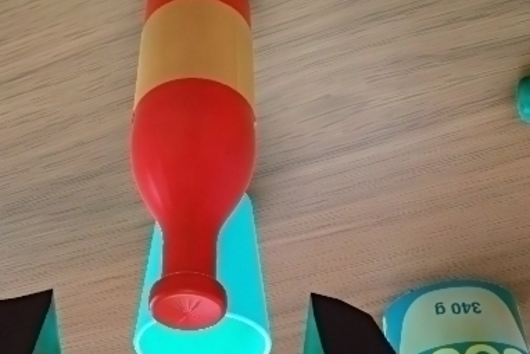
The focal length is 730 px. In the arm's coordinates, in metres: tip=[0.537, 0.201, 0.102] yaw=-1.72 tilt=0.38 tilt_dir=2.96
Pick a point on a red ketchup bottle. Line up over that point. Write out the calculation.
Red ketchup bottle: pixel (176, 138)
Where the gripper would land: (183, 310)
Gap right in the picture ≈ -0.003 m
Gap up in the picture ≈ 0.012 m
Picture right, in the arm's axes = (cos(yaw), sin(yaw)) = (cos(-1.72), sin(-1.72)) = (-0.149, -0.989)
Picture up, in the arm's axes = (-sin(yaw), cos(yaw)) = (0.989, -0.149)
Move = gap right * picture right + gap up * picture up = -0.003 * (-0.149, -0.989) + 0.012 * (0.989, -0.149) = (0.012, 0.001) m
New position = tip + move = (0.537, 0.201) + (0.012, 0.001) = (0.549, 0.202) m
Distance to move = sqrt(0.012^2 + 0.001^2) = 0.012 m
Lined up already (within 0.02 m)? 0.012 < 0.02, so yes
